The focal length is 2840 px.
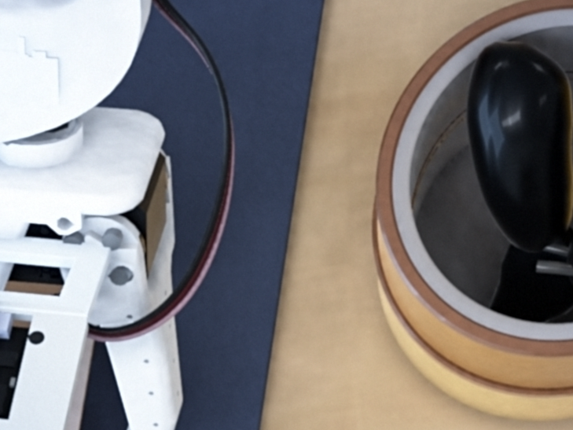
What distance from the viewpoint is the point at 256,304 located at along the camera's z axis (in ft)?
2.661

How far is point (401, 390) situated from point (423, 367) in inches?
0.54

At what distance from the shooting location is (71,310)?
660mm

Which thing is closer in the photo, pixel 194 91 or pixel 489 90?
pixel 489 90

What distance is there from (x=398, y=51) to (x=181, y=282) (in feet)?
0.562

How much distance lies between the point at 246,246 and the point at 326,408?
52 mm

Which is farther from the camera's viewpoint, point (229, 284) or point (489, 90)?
point (229, 284)

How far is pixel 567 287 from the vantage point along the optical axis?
0.761 meters

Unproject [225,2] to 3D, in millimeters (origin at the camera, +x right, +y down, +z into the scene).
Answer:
(-18, -63, 836)

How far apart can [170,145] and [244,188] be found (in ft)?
0.083

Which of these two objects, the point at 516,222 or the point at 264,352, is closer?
the point at 516,222

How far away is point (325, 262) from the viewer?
2.679ft

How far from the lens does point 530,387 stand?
0.761m

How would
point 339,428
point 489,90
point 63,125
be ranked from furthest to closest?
point 339,428
point 489,90
point 63,125

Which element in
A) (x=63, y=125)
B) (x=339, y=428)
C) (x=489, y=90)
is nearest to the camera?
(x=63, y=125)

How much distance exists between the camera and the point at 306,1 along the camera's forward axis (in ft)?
2.740

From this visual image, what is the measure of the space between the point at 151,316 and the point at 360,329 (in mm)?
139

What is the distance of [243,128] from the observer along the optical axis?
0.825 m

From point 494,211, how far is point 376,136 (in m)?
0.086

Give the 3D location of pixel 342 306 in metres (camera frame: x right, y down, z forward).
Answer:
(0.016, 0.026, 0.813)

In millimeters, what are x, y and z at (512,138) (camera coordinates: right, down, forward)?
(59, -20, 735)

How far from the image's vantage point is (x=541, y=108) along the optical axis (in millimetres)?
734

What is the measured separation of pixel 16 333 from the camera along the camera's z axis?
2.167 ft
